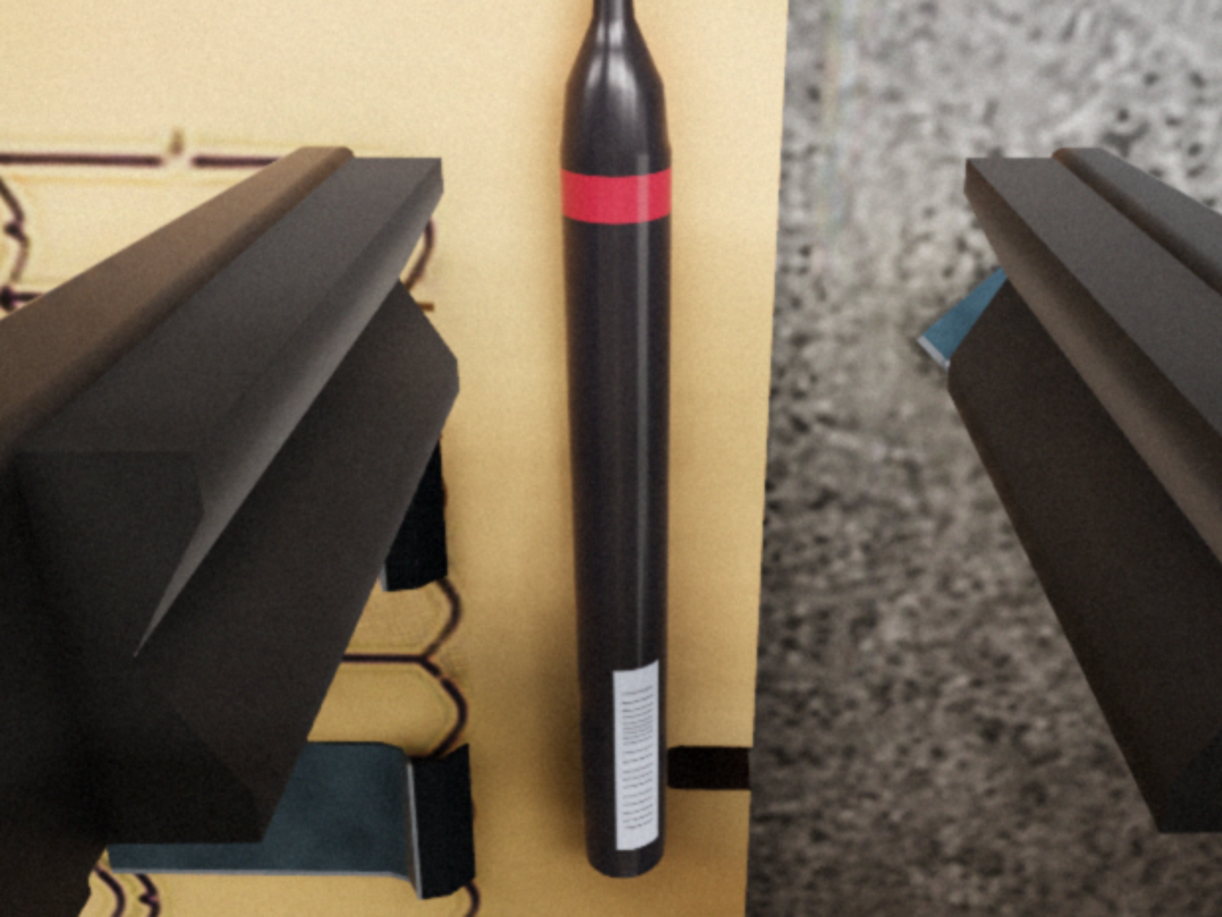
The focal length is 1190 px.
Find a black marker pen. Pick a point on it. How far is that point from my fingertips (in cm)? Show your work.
Where the fingertips would meet: pixel (704, 271), depth: about 10.6 cm
Black marker pen: pixel (627, 606), depth: about 14.5 cm
Ahead = object depth - fingertip depth = 14.5 - 10.6 = 3.9 cm
Right of the fingertips: about -1.0 cm
Down from the fingertips: about 3.9 cm
Distance = sqrt(ahead^2 + right^2 + down^2) = sqrt(3.9^2 + (-1.0)^2 + 3.9^2) = 5.6 cm
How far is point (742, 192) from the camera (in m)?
0.138
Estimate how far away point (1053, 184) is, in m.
0.093
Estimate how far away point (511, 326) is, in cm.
14.4
